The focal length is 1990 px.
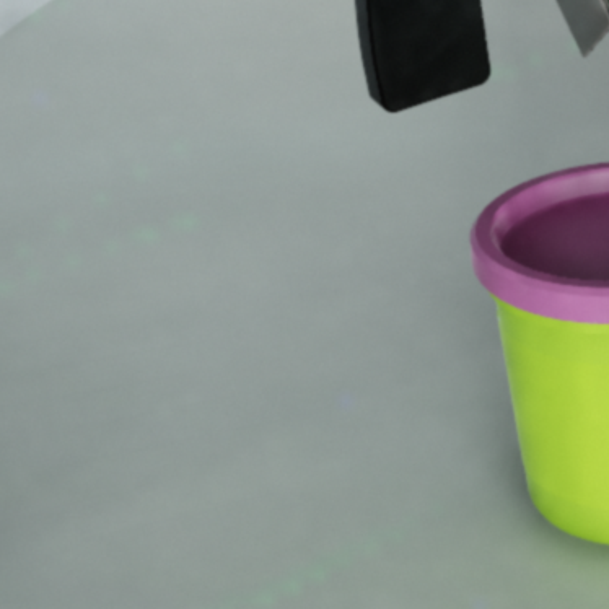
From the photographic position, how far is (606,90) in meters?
0.510

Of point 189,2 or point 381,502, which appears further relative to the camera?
point 189,2

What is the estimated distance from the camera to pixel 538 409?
327 mm

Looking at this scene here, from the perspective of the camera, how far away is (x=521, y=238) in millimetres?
332

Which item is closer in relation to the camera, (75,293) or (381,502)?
(381,502)

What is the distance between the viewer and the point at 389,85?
345 mm

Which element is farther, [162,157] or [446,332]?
[162,157]

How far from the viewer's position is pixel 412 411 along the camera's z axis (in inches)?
15.06

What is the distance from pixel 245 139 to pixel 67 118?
0.199 feet

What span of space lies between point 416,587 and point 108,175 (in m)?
0.207

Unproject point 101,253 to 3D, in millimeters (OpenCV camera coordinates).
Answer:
(-48, -12, 468)

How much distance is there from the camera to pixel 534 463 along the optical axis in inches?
13.22

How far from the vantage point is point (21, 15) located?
2.137 meters

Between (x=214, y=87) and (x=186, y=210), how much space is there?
82 millimetres

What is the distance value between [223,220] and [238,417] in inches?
3.70

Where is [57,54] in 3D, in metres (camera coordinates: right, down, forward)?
(-0.075, -0.076, 0.600)

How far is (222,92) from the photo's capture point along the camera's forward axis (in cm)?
55.1
